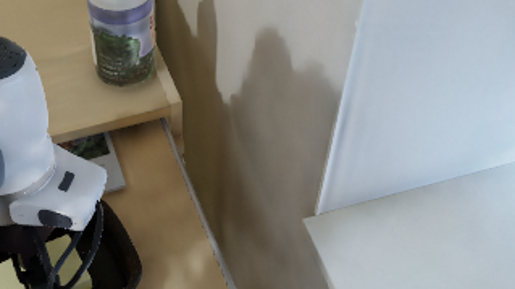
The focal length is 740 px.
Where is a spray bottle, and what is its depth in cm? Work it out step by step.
Pixel: (123, 7)
Edge pixels: (87, 12), (153, 9)
Size in pixels = sqrt((153 - 87)**2 + (12 - 9)**2) = 66 px
Physical size ~ 8.5 cm
Depth = focal length * physical size / size in pixels = 740 * 8.5 / 66 = 95.3 cm
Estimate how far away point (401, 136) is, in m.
0.806
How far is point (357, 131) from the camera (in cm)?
77.0
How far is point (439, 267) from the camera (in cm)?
81.3
